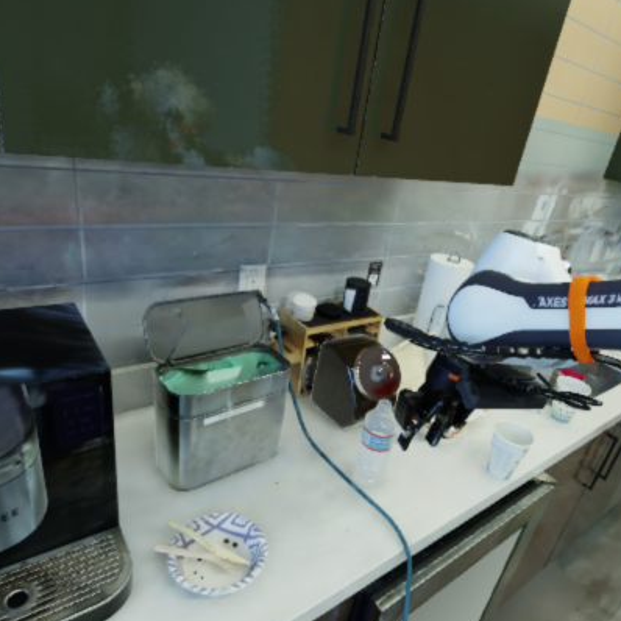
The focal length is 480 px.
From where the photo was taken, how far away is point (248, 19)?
58.5 centimetres

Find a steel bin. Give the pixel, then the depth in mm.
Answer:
[202, 354], 922 mm

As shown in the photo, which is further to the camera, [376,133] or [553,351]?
[376,133]

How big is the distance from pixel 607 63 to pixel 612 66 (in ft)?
0.136

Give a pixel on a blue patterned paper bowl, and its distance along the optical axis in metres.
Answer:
(236, 529), 0.801 metres

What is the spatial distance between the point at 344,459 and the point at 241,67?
2.511 ft

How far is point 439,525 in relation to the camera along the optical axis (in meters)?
0.882

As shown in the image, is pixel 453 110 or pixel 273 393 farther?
pixel 273 393

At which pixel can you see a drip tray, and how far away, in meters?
(63, 609), 0.629 meters

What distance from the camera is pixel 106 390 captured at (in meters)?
0.651

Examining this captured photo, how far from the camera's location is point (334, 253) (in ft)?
4.173

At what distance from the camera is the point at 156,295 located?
1034 mm

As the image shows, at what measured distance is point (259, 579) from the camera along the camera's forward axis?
0.740m

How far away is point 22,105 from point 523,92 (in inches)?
33.41

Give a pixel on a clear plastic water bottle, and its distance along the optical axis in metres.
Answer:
(373, 439), 0.899 metres

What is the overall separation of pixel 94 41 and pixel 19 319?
41.8 cm

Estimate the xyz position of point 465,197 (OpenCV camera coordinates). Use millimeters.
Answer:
(495, -353, 1491)

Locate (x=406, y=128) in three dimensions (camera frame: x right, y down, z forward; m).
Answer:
(0.161, -0.297, 0.791)

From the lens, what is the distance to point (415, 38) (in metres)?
0.693

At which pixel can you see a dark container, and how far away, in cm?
(337, 367), 108.8 cm

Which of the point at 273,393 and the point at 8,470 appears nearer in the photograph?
the point at 8,470

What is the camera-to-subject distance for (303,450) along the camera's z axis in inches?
40.71
